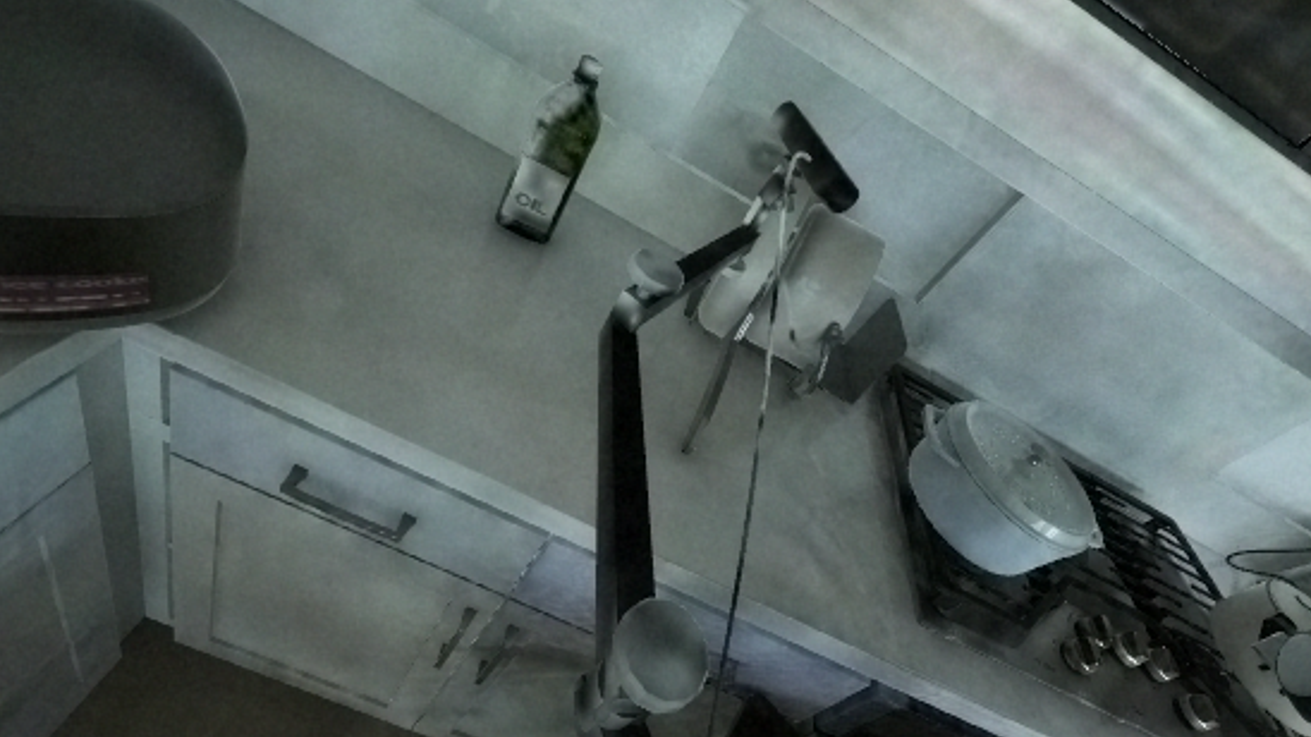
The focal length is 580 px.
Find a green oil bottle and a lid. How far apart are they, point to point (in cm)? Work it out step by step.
Green oil bottle: at (553, 137), depth ≈ 81.7 cm
Lid: at (1027, 479), depth ≈ 81.5 cm
Gap in the image plane ≈ 81.6 cm
Depth gap = 81.7 - 81.5 = 0.2 cm
Straight-line distance = √(gap in the image plane² + depth gap²) = √(81.6² + 0.2²) = 81.6 cm
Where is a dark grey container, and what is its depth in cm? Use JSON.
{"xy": [84, 132], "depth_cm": 44.0}
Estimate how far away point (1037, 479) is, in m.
0.829
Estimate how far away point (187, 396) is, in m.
0.626
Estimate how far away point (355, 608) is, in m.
0.861
